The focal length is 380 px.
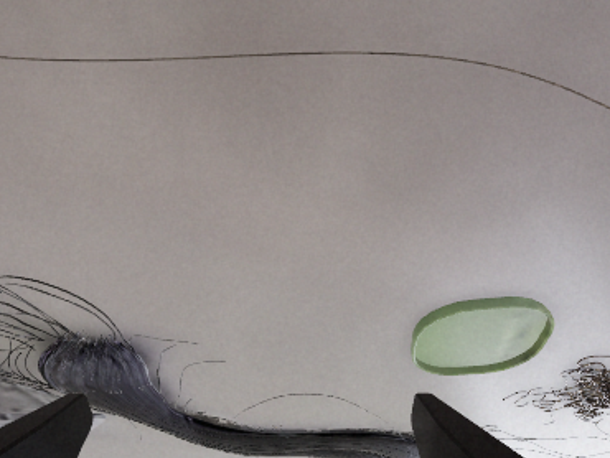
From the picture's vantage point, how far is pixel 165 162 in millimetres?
127

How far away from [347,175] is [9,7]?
0.100 m

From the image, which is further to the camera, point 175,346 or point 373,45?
point 175,346

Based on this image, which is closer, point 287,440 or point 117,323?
point 117,323

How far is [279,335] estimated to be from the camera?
19.8 centimetres

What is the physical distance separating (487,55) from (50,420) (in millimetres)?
138

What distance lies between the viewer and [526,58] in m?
0.107

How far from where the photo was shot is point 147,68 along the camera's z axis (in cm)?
10.7

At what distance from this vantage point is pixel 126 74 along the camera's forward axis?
0.354ft

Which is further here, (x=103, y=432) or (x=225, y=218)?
(x=103, y=432)

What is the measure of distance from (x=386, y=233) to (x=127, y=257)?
0.106 metres

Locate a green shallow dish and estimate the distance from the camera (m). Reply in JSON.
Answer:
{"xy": [510, 318], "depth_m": 0.184}

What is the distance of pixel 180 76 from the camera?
0.356 feet

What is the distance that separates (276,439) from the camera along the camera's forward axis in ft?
0.949

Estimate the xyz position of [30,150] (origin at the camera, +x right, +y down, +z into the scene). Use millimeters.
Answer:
(-88, -25, 123)

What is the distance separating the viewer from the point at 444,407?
8.6 cm

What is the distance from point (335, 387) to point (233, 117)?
19.0cm

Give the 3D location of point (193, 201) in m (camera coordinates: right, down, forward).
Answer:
(-0.040, -0.009, 0.138)
